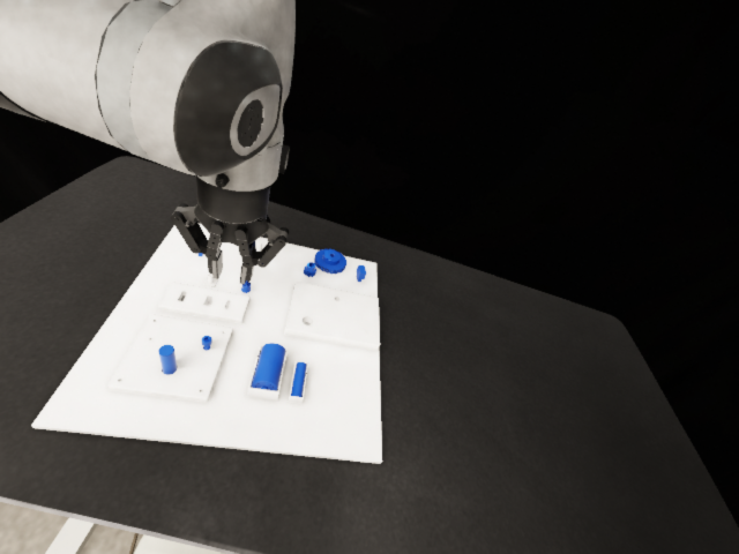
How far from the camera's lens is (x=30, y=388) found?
0.39 meters

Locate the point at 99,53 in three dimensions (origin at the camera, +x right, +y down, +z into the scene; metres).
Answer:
(-0.145, -0.120, 0.185)

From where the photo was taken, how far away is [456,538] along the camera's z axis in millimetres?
402

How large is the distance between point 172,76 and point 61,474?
39.6 cm

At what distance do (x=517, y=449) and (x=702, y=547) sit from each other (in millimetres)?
279

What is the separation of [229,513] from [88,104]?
38.1 cm

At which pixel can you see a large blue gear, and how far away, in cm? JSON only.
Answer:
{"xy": [337, 263], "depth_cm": 65.8}

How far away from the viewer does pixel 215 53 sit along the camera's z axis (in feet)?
0.64

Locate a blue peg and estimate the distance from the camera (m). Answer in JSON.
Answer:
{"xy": [168, 367], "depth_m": 0.415}

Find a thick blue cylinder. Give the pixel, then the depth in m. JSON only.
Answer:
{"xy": [277, 353], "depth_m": 0.462}

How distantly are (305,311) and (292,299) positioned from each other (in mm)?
30

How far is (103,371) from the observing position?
41.4 cm

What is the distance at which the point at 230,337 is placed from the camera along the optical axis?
490 millimetres

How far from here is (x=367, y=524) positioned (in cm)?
38.6

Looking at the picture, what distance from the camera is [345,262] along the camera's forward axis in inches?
26.35

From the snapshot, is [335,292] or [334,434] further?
[335,292]

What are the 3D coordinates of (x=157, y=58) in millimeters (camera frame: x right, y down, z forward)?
(-114, -118, 185)

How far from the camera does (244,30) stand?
0.728 ft

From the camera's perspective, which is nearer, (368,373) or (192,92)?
(192,92)

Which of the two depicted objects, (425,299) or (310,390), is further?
(425,299)
